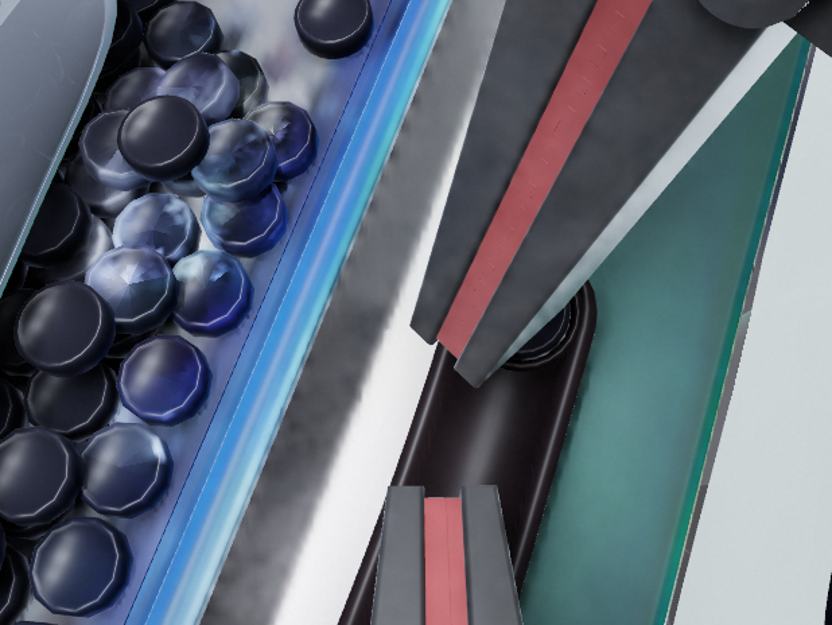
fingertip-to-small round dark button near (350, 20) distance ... 11.6 cm.
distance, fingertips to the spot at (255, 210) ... 8.2 cm.
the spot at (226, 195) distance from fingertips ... 8.3 cm.
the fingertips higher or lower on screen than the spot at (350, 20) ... Lower.
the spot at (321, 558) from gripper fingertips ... 4.2 cm.
